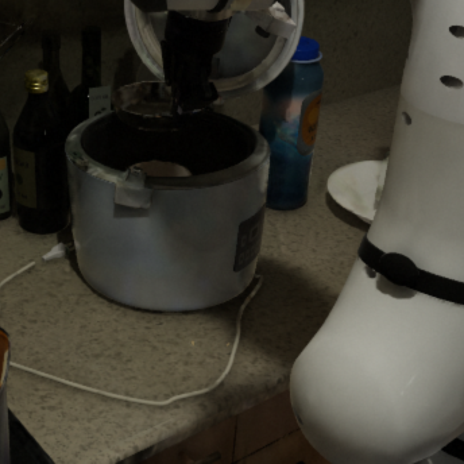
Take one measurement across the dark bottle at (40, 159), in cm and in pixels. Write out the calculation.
Real size ~ 22.1 cm
Edges: (38, 93), (43, 234)
Size in the image = sqrt((43 - 38)**2 + (234 - 93)**2) = 141 px
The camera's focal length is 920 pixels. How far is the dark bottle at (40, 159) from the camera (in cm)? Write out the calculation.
Depth = focal length * real size / size in the image = 920 * 22.1 / 141 = 144.2 cm
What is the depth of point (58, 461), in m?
1.015
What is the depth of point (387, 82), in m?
2.037
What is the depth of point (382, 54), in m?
1.984
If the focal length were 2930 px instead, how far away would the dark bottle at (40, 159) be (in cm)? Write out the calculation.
Depth = focal length * real size / size in the image = 2930 * 22.1 / 141 = 459.2 cm
